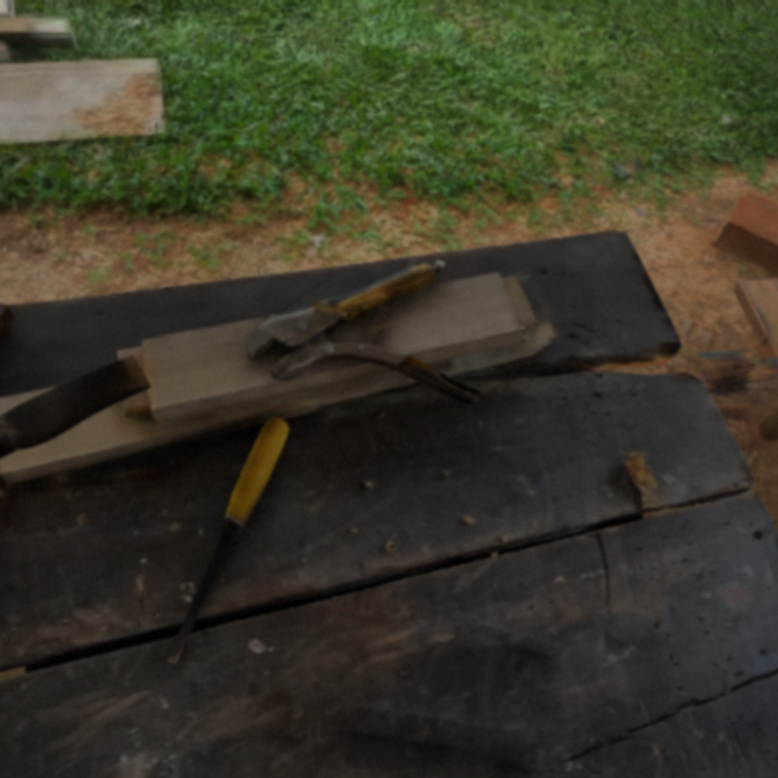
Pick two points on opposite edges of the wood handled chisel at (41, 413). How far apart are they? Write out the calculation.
Actual size: about 3.5 cm
Edges: (33, 397), (53, 437)
Size in the image = sqrt((53 - 33)^2 + (437 - 397)^2) = 45 px
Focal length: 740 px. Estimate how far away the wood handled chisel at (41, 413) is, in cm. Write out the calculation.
Distance = focal length * actual size / size in the image = 740 * 3.5 / 45 = 57.6 cm
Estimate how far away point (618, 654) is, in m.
0.694
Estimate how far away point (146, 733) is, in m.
0.600
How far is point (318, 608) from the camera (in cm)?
66.9
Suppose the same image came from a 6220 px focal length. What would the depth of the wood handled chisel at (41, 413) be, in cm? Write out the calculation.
Distance = focal length * actual size / size in the image = 6220 * 3.5 / 45 = 483.8 cm
